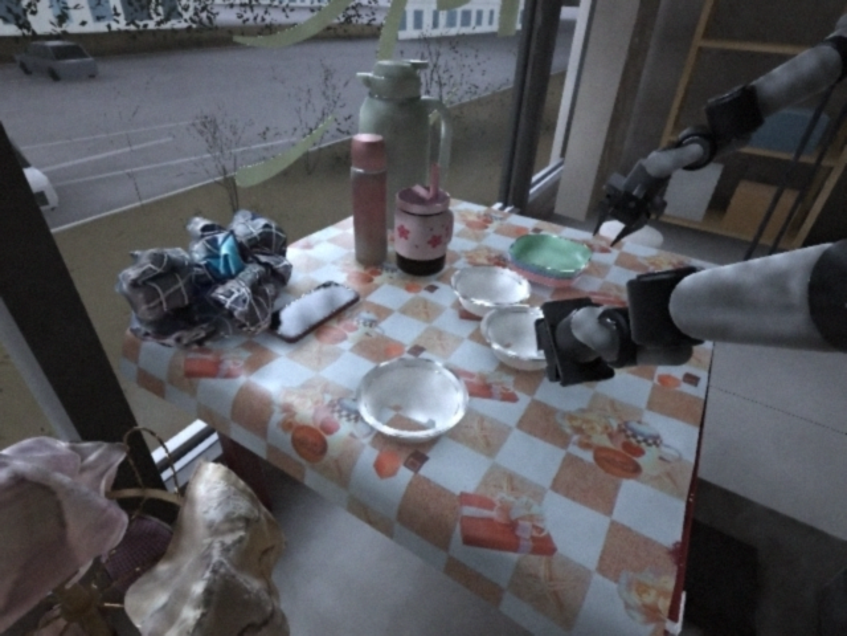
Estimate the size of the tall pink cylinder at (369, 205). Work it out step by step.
Real span ≈ 18.4 cm
Edges: (369, 171), (369, 266)
Span in the image = 266 - 171 = 95 px
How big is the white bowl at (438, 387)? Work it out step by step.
Real span ≈ 13.3 cm
Edges: (356, 400), (468, 400)
Span in the image = 468 - 356 = 112 px
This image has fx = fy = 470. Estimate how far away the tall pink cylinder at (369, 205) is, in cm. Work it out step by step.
Distance = focal length * real span / span in the image = 470 * 18.4 / 95 = 91.0 cm
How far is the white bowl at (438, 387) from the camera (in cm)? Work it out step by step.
Distance = focal length * real span / span in the image = 470 * 13.3 / 112 = 55.8 cm
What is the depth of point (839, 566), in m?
0.835
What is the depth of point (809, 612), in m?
0.768
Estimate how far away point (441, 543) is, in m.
0.501
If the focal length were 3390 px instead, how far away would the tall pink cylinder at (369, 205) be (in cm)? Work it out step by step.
Distance = focal length * real span / span in the image = 3390 * 18.4 / 95 = 656.6 cm
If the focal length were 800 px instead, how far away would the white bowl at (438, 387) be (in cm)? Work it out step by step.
Distance = focal length * real span / span in the image = 800 * 13.3 / 112 = 95.0 cm
